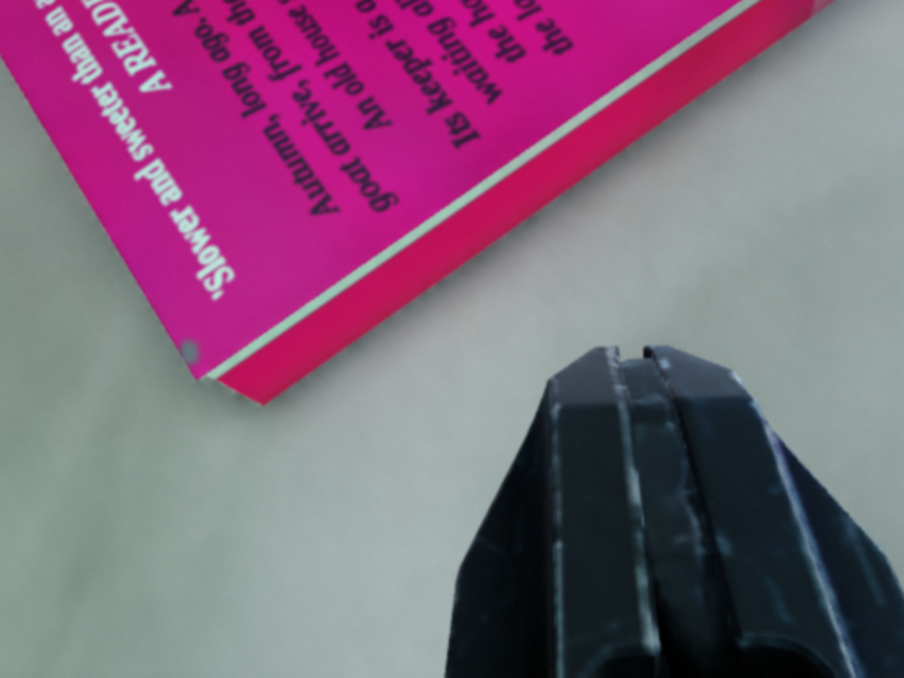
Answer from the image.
TCP correction for the spot at 207,531 = Left by 7.5 centimetres, then down by 6.2 centimetres.
sensor-to-spot at 207,531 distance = 16.4 centimetres.
end effector to the spot at 612,94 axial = 6.8 centimetres.
L/R of the spot at 14,477 w.r.t. gripper = Left.
forward TCP travel left to the spot at 14,477 = 4.2 centimetres.
vertical error from the gripper axis to the spot at 612,94, wrist view = Up by 1.4 centimetres.
